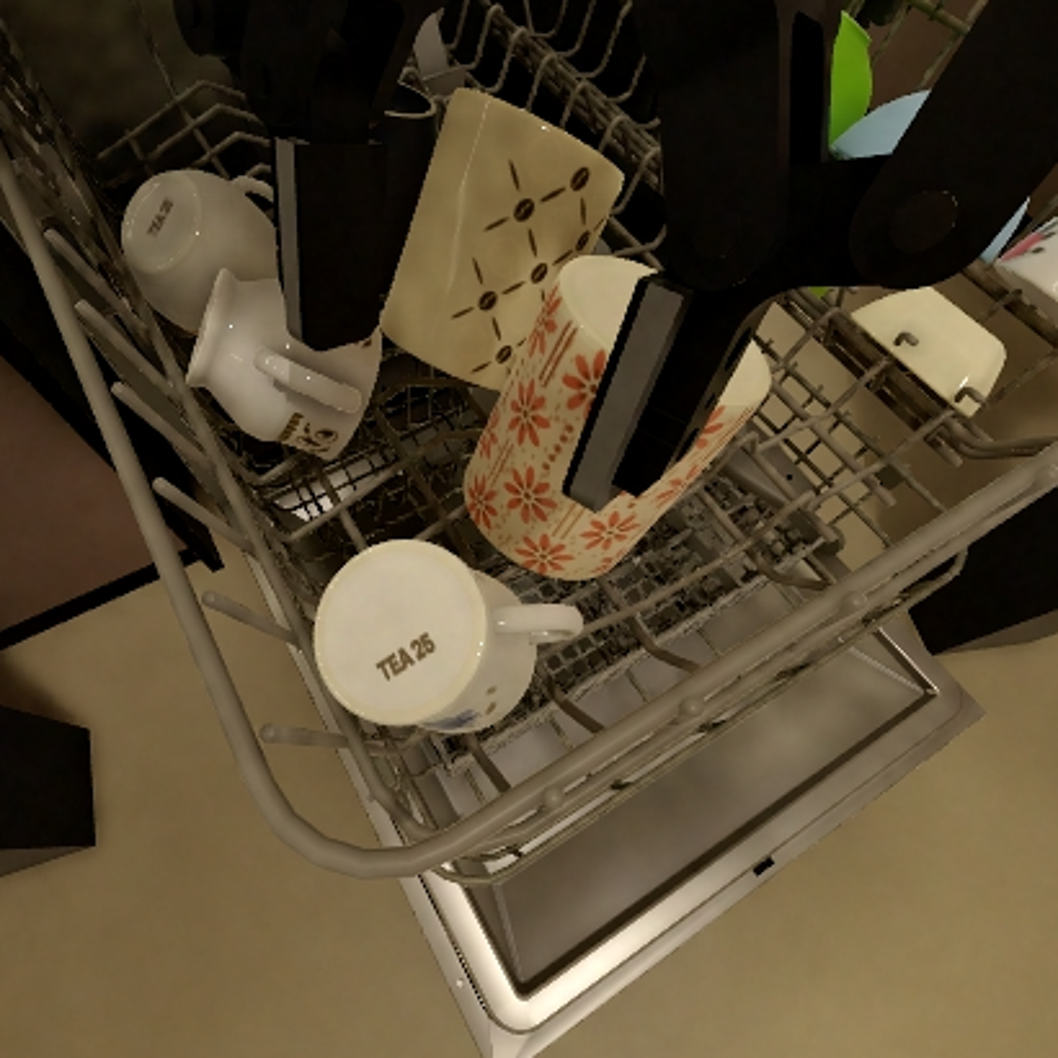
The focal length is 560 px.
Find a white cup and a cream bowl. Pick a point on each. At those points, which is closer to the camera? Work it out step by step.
White cup: pixel (481, 646), depth: about 15.6 cm
Cream bowl: pixel (950, 365), depth: about 25.1 cm
Comparison: 15.6 < 25.1
Closer: white cup
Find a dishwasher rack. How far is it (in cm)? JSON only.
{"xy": [842, 602], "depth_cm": 13.6}
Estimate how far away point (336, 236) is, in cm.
11.3
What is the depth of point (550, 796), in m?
0.12
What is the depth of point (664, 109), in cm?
6.2
